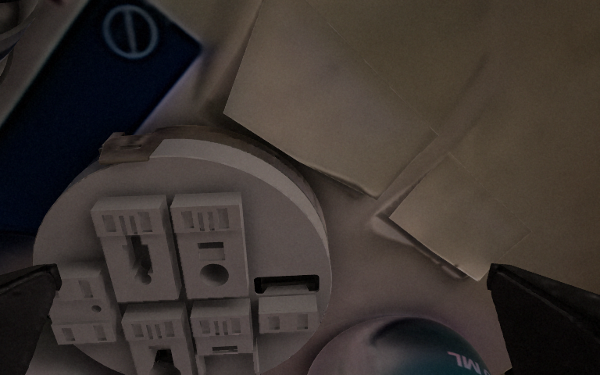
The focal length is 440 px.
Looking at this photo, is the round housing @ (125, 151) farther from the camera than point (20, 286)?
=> Yep.
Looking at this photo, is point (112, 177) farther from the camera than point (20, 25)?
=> Yep.
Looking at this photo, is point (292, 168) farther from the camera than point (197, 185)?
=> Yep.
